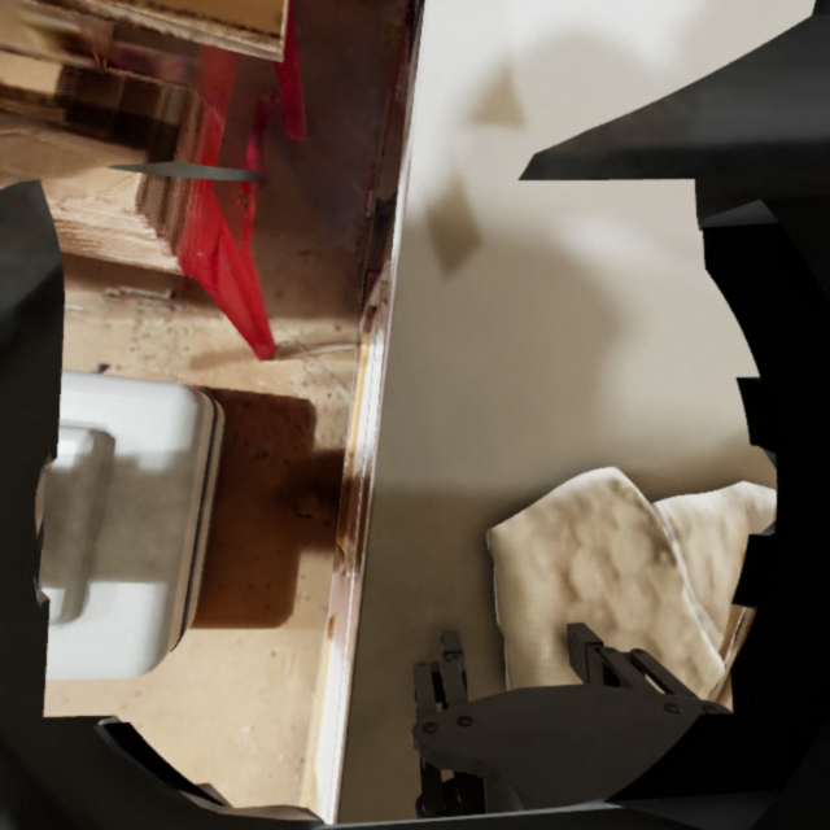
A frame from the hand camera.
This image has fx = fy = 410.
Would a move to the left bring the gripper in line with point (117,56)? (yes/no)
yes
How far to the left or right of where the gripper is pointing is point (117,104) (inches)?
left 9.8 in
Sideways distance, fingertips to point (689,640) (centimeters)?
right 8.7 cm
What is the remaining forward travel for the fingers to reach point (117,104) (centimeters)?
7.3 cm
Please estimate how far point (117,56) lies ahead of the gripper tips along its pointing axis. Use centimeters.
7.3 cm
